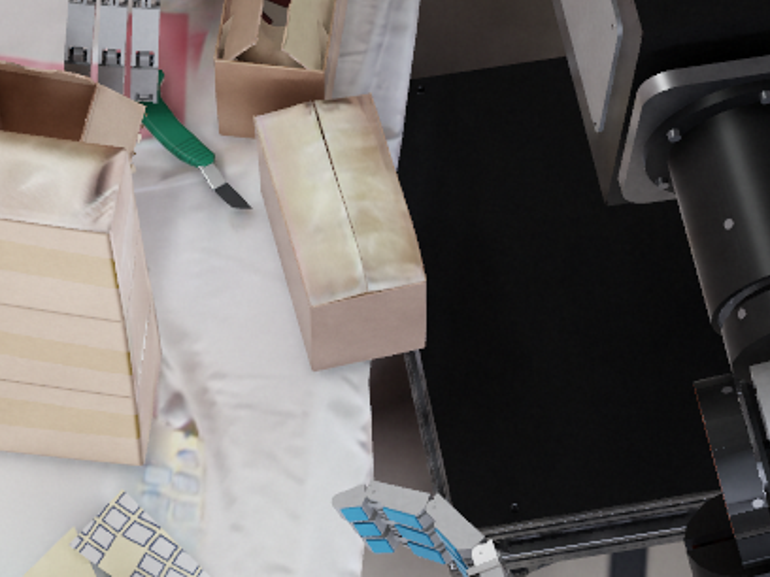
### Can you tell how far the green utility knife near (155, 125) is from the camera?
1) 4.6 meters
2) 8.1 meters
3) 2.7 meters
3

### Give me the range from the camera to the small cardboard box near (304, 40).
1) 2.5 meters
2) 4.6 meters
1

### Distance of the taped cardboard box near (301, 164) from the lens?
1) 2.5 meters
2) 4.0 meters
1

